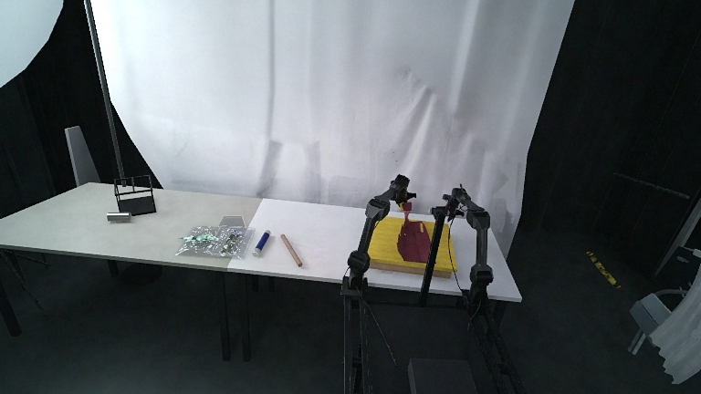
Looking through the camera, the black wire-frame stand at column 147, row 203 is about 2.53 m away.
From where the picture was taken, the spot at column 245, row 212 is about 2.57 m away.
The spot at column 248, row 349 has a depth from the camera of 2.43 m.
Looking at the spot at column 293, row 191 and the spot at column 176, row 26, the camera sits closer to the spot at column 176, row 26.
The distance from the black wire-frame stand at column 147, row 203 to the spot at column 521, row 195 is 2.40 m.
